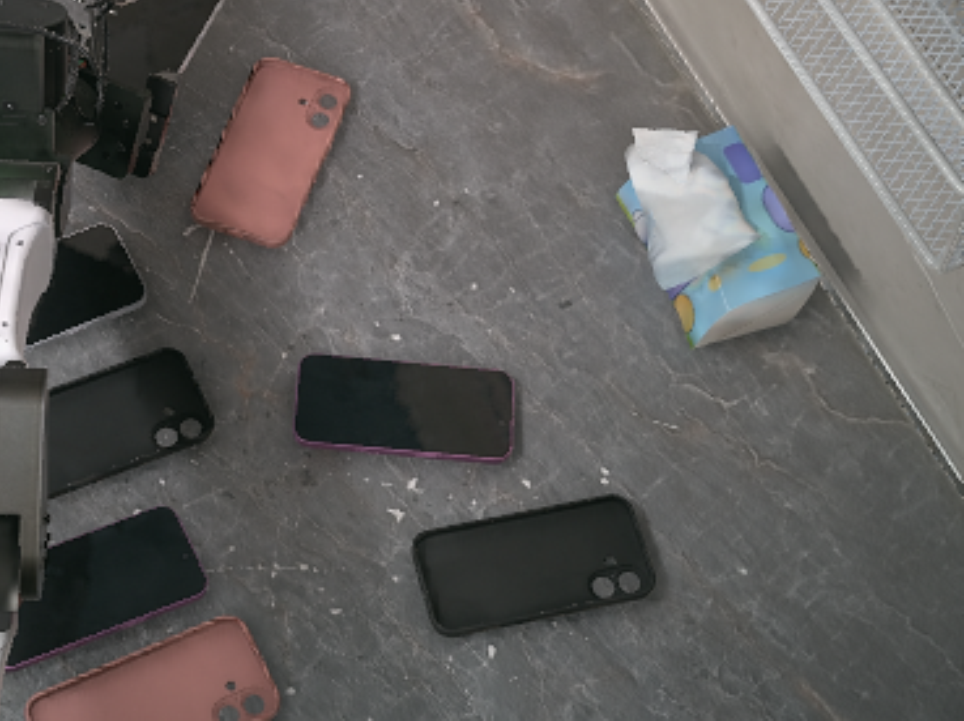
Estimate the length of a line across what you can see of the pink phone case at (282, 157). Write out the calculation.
Real size ≈ 7.7 cm
Edge pixels: (222, 130), (318, 173)
Size in pixels = √((318 - 222)² + (173 - 130)²) = 105 px
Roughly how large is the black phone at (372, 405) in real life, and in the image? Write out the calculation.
Real size ≈ 14.6 cm
Edge pixels: (295, 399), (511, 418)
Size in pixels = √((511 - 295)² + (418 - 399)²) = 217 px
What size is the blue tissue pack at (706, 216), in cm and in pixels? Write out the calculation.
Real size ≈ 15.4 cm
Edge pixels: (662, 131), (765, 328)
Size in pixels = √((765 - 662)² + (328 - 131)²) = 222 px
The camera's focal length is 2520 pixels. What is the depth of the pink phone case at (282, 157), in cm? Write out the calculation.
Distance = focal length × real size / size in pixels = 2520 × 7.7 / 105 = 184.8 cm
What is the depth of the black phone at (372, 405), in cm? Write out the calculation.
Distance = focal length × real size / size in pixels = 2520 × 14.6 / 217 = 169.5 cm
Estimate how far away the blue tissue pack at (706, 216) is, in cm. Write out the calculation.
Distance = focal length × real size / size in pixels = 2520 × 15.4 / 222 = 174.8 cm
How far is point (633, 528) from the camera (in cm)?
166.4
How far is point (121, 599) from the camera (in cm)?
161.2
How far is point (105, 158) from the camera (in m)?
1.675
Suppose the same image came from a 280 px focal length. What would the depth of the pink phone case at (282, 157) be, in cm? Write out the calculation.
Distance = focal length × real size / size in pixels = 280 × 7.7 / 105 = 20.5 cm
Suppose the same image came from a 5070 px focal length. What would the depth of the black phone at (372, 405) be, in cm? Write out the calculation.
Distance = focal length × real size / size in pixels = 5070 × 14.6 / 217 = 341.1 cm
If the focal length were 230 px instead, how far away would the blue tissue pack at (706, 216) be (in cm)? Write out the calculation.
Distance = focal length × real size / size in pixels = 230 × 15.4 / 222 = 16.0 cm
